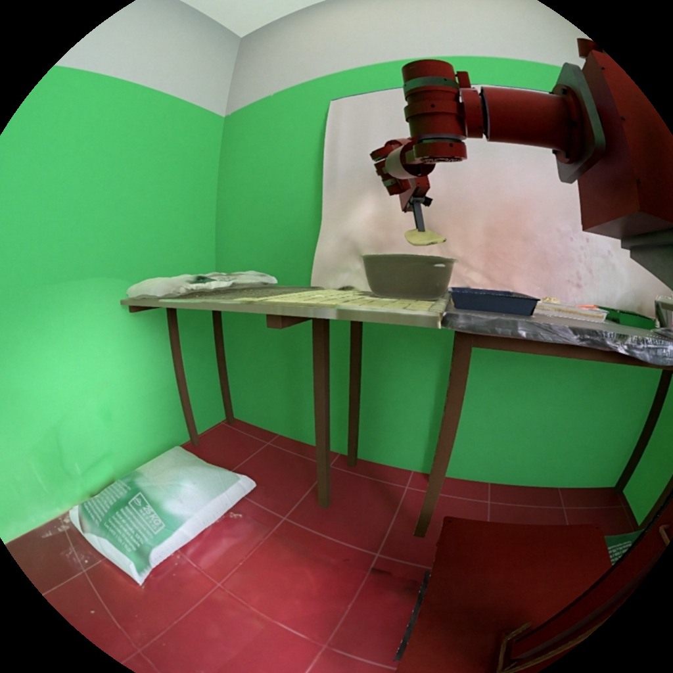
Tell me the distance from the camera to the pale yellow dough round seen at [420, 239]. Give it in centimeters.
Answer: 69.7
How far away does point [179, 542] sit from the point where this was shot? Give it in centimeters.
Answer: 62.7
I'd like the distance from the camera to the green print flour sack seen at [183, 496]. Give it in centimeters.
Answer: 75.3
